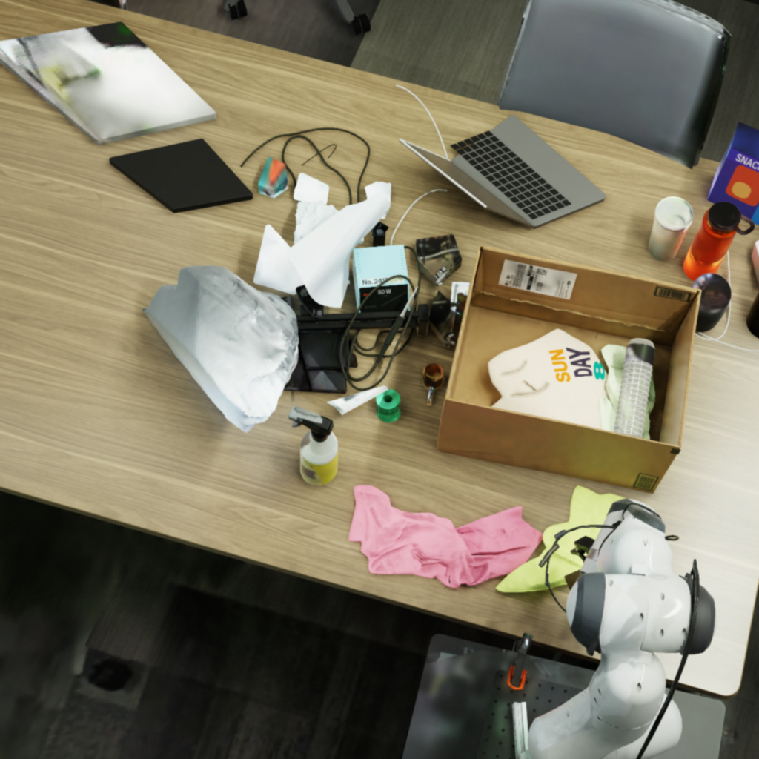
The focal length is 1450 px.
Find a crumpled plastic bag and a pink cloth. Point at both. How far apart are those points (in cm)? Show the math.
Crumpled plastic bag: pixel (212, 341), depth ≈ 285.7 cm
Pink cloth: pixel (456, 550), depth ≈ 290.8 cm
Offset across the image ≈ 64.1 cm
Depth offset = 290.8 − 285.7 = 5.1 cm
Straight-line distance = √(offset across the image² + depth offset²) = √(64.1² + 5.1²) = 64.3 cm
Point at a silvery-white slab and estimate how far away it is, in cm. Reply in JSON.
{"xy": [81, 78], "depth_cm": 338.0}
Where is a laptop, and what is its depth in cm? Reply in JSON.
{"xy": [502, 158], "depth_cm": 333.6}
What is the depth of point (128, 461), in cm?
300.5
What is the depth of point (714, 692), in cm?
284.2
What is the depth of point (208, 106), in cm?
335.9
